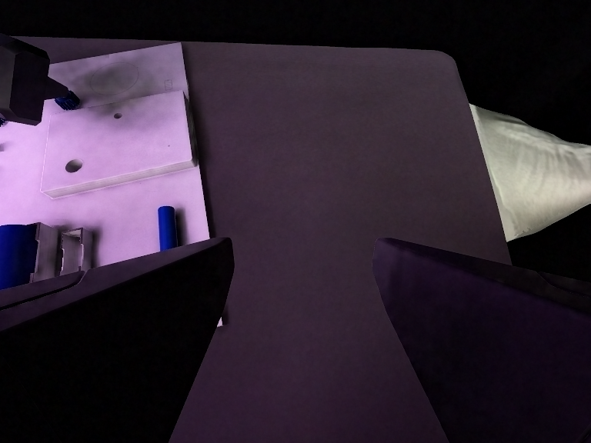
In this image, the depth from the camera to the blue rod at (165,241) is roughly 235 mm.
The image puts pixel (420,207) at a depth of 271 mm.
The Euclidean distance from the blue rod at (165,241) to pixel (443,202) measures 277 mm.
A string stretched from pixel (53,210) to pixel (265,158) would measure 221 mm.
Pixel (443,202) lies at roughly 274 mm from the camera.
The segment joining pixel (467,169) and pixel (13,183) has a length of 490 mm.
